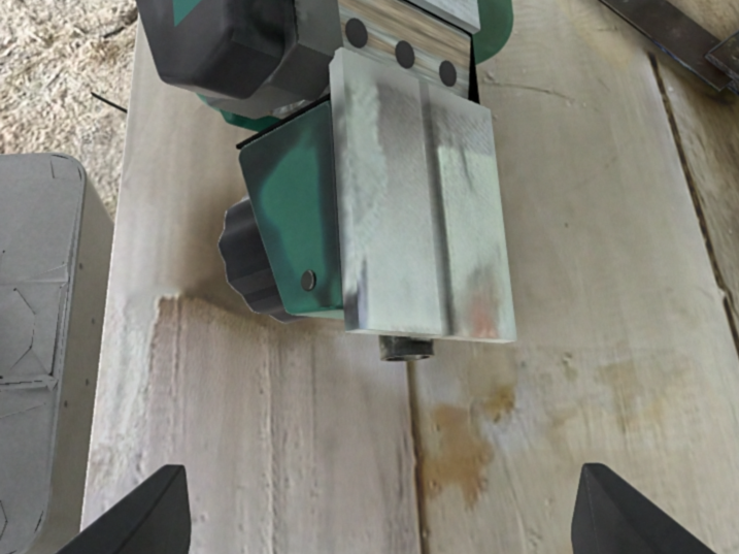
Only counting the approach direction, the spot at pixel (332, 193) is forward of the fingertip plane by 13 centimeters.
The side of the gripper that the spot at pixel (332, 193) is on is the left.
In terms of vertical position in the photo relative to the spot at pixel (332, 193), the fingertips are further down.
